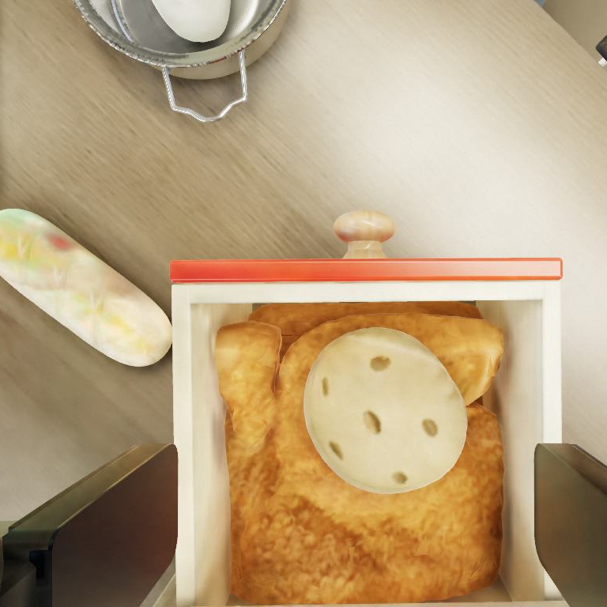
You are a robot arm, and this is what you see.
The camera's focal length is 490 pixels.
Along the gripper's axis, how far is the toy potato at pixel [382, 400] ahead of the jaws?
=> approx. 1.8 inches
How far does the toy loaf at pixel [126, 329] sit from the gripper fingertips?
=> approx. 6.2 inches
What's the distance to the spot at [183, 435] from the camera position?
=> approx. 5.6 inches
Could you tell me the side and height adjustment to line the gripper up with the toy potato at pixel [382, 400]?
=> 0.3 inches to the right, 0.3 inches up
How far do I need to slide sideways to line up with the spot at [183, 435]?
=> 2.0 inches to the left
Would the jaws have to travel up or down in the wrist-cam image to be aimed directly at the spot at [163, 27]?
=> up
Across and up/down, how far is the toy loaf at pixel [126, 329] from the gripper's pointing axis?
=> 4.1 inches to the left, 0.9 inches up
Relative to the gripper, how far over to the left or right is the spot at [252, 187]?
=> 2.1 inches to the left
